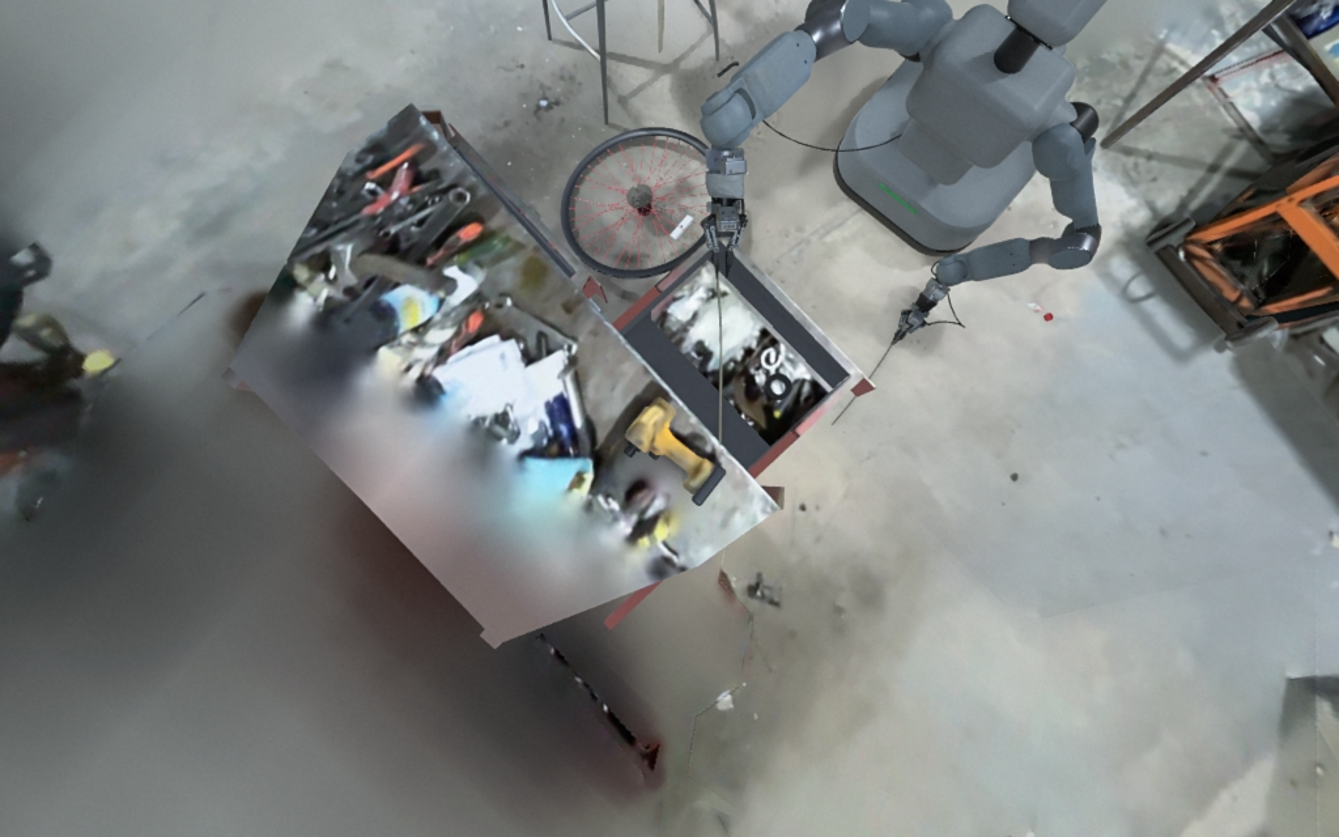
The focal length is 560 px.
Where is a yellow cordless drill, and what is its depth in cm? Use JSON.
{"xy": [701, 475], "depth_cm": 103.7}
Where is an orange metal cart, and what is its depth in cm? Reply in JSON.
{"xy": [1245, 247], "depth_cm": 187.4}
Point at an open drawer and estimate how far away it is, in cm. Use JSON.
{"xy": [766, 349], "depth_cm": 124.9}
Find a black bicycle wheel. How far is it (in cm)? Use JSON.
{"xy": [705, 147], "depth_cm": 198.7}
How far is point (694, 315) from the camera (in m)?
1.259
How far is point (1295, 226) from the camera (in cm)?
164.3
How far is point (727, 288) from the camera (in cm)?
126.5
